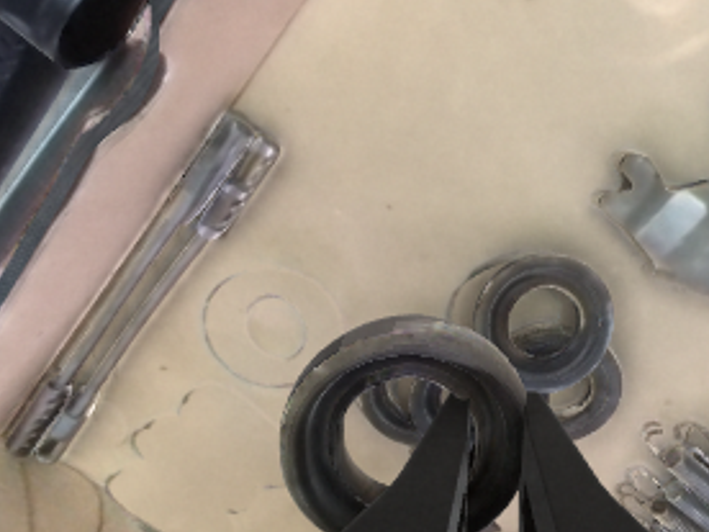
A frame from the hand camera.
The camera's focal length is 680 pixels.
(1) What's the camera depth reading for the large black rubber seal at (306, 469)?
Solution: 117 millimetres.
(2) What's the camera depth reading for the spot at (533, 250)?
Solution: 213 millimetres.
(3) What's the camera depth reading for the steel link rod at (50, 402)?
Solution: 267 millimetres.
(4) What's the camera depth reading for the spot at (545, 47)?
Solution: 189 millimetres.
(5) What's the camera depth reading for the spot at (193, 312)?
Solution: 251 millimetres.
